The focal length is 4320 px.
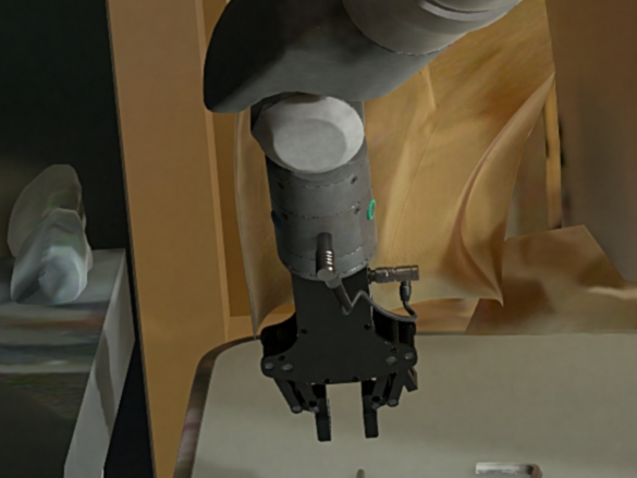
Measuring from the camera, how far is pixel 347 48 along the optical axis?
7.199ft

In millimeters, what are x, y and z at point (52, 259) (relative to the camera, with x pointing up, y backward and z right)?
(-13, -2691, -166)

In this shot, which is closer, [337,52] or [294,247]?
[337,52]

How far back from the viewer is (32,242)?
2.755 m

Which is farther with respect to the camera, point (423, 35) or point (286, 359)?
point (286, 359)

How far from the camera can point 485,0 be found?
2.014 metres

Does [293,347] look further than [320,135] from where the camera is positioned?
Yes

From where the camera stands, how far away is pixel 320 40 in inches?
86.53

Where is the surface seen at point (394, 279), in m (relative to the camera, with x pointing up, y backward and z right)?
(-0.023, -2.435, 0.043)

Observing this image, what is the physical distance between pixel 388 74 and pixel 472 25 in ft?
0.360

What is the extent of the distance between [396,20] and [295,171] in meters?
0.216

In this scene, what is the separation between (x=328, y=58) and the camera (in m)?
2.208

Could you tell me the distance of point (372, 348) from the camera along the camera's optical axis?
97.03 inches

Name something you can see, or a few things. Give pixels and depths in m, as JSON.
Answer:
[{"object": "large hex key", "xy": [514, 467], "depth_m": 2.635}]

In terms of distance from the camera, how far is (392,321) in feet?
8.133

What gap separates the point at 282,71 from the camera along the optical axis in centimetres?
223.4

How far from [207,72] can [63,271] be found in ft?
1.277

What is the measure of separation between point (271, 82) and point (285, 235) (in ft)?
0.524
